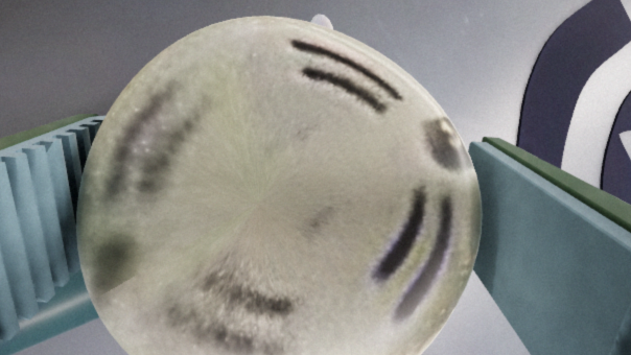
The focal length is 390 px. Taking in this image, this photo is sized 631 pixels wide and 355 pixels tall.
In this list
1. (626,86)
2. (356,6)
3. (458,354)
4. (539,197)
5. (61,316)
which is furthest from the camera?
(626,86)

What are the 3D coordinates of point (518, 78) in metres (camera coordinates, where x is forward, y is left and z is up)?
(0.414, -0.217, 0.106)

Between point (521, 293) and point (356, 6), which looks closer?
point (521, 293)

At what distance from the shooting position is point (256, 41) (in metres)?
0.06

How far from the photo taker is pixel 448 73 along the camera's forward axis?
36.7 centimetres

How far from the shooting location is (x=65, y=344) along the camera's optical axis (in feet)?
0.64

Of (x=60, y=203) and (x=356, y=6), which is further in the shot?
(x=356, y=6)

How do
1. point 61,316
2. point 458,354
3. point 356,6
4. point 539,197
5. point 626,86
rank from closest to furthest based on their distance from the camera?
point 539,197, point 61,316, point 458,354, point 356,6, point 626,86

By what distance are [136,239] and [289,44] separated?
4.0cm

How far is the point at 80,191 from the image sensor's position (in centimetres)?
6.4

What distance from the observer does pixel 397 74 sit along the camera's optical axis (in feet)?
0.21

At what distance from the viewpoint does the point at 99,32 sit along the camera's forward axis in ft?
0.77

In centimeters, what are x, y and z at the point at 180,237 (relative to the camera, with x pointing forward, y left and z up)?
(6.0, 2.1, -0.9)

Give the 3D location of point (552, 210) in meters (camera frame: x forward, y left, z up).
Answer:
(0.053, -0.032, -0.004)

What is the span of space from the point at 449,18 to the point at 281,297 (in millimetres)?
395

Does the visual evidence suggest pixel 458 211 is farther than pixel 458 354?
No

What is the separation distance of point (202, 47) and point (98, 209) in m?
0.03

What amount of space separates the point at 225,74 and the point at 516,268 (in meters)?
0.06

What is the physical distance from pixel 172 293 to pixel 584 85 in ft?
1.79

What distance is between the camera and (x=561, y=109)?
17.00 inches

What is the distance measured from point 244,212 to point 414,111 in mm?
31

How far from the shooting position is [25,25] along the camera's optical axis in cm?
21.7

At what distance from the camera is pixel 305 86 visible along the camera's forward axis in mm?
61
